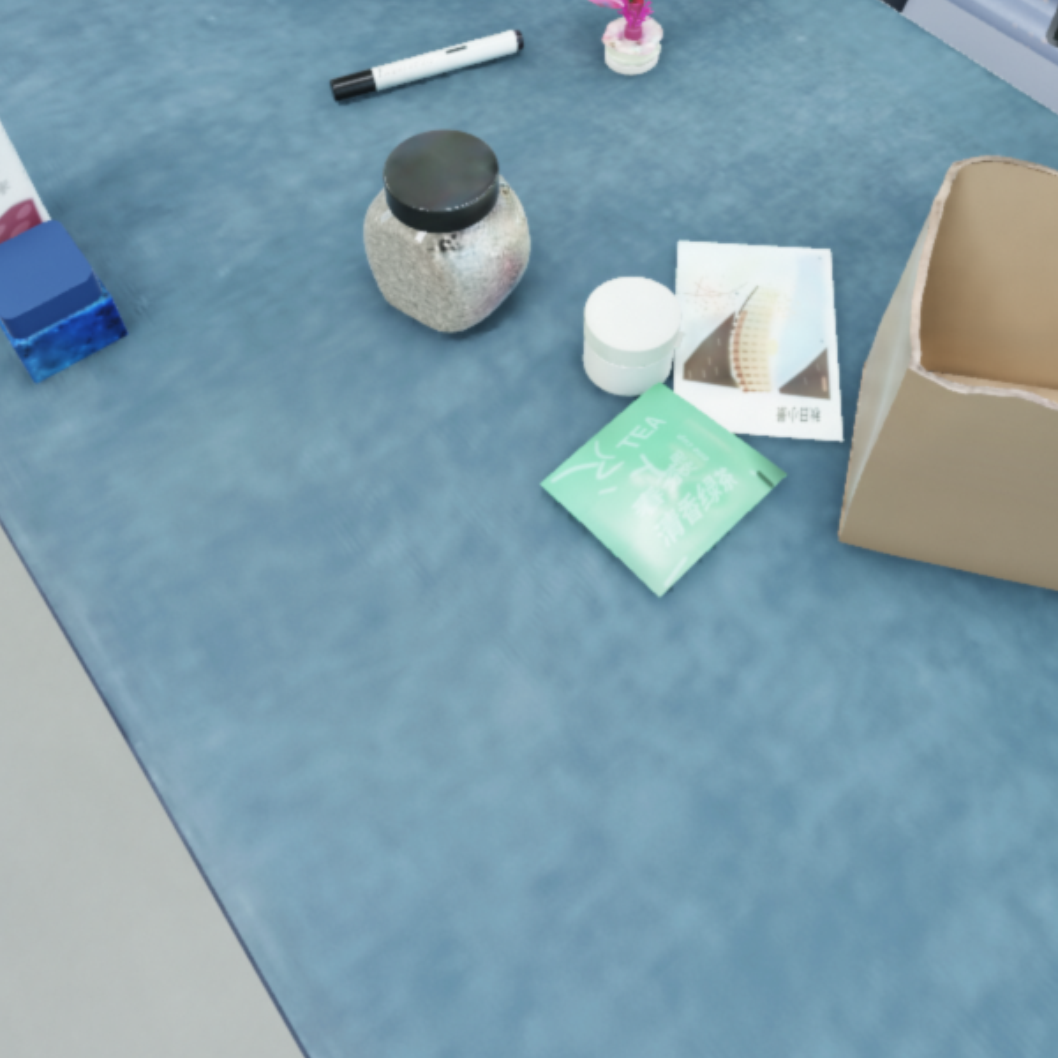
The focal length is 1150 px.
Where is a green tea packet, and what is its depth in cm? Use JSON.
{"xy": [628, 485], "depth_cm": 62.1}
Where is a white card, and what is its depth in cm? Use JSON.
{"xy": [778, 372], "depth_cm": 66.7}
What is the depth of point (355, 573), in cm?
62.0
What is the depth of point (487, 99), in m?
0.818
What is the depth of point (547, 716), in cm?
56.8
